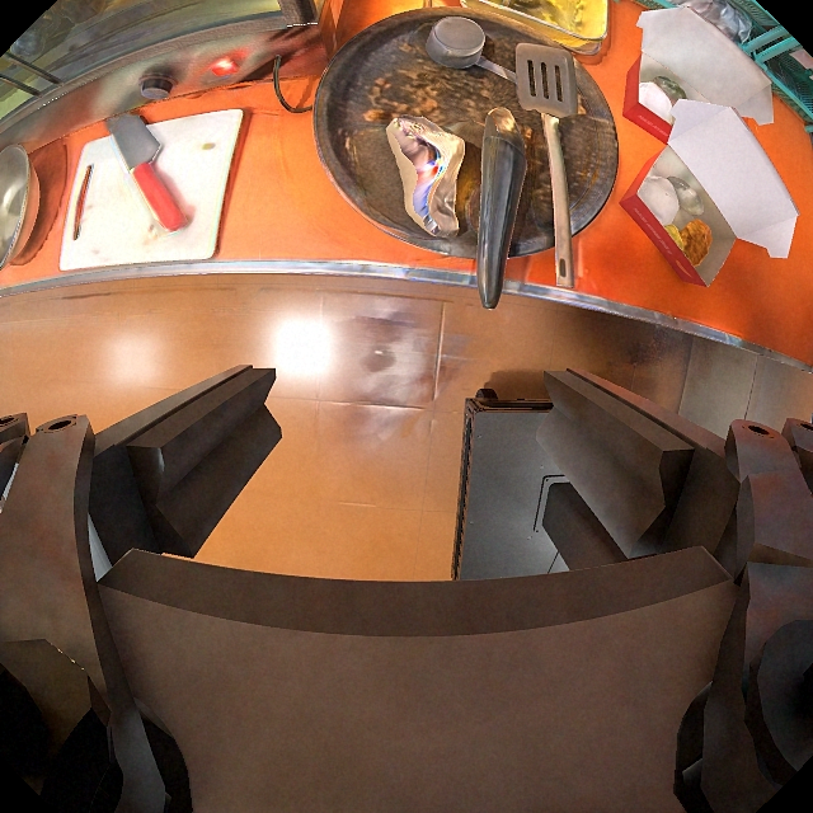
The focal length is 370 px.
**Question:** Please say distance from gripper finger tip until the grey round container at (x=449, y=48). Answer in mm. Reply in plain English.
**Answer:** It's 424 mm.

**Question:** offset fingertips→point (x=463, y=220), gripper frame, all three axes
Answer in mm. Reply in plain English.
**Answer:** 60 mm to the right, 110 mm up and 287 mm forward in the gripper frame.

**Question:** Which way is the crumpled plastic bag at (x=423, y=170) from the gripper, left or right? Reply in plain English.
**Answer:** Right, that's it.

**Question:** What move in the plane perpendicular to the gripper's axis makes the tool tip face the black utensil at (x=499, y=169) head-on in mm? Reply in plain English.
**Answer:** 84 mm to the right and 149 mm up should do it.

**Question:** In the image from the wrist camera, what shift lines the gripper up on point (x=384, y=126) in mm? Reply in plain English.
**Answer:** Go 24 mm to the left and 225 mm up.

**Question:** fingers to point (x=535, y=114) how far
Answer in mm. Reply in plain English.
**Answer:** About 429 mm.

**Question:** Moving forward 410 mm along where it's aimed, does the hand stay short of the crumpled plastic bag at (x=423, y=170)? True or false?
**Answer:** False

